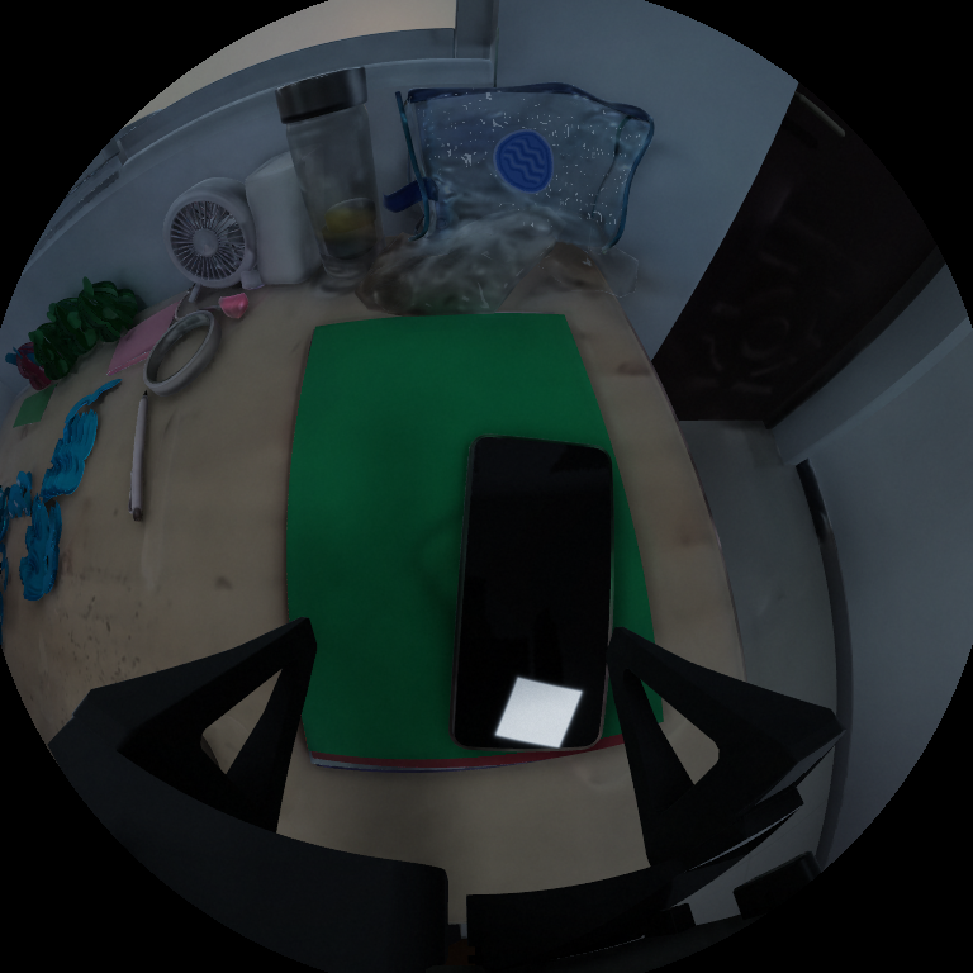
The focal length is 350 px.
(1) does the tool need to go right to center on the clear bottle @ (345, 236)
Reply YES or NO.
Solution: NO
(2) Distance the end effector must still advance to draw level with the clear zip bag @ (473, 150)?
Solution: 15.4cm
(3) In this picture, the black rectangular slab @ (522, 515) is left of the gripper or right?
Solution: Right
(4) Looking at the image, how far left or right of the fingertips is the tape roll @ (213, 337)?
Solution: Left: 22.9cm
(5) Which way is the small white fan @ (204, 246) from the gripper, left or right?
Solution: Left
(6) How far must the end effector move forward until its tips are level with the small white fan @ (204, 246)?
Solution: 20.6cm
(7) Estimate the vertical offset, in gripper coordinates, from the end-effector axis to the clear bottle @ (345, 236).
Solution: Up: 20.4cm
